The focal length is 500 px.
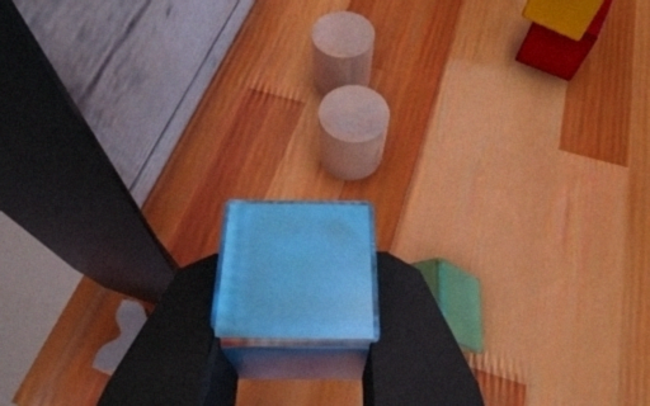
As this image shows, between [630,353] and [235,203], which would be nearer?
[235,203]

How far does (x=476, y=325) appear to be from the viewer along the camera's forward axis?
191 millimetres

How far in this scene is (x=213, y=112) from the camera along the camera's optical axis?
0.24 meters

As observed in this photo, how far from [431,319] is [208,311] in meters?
0.04

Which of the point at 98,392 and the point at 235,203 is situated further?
the point at 98,392

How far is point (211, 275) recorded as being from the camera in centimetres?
9.9

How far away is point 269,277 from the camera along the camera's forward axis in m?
0.09

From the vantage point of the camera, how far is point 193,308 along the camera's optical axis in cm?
9.2

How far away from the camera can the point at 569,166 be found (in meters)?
0.23

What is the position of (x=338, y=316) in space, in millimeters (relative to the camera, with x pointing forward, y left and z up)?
(89, -2, -20)

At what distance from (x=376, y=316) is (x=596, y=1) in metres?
0.19

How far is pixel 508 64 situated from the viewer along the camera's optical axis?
0.26 m

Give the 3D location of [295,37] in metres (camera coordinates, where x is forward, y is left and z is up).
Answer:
(0.266, 0.016, 0.087)

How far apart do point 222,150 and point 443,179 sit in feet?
0.33

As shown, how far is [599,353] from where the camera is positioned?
0.19 metres

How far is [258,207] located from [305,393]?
0.11m

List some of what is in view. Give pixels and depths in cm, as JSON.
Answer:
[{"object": "blue cube", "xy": [279, 291], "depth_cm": 9.1}, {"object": "wooden cylinder", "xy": [349, 155], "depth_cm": 20.7}]

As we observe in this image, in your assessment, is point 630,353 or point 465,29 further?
point 465,29
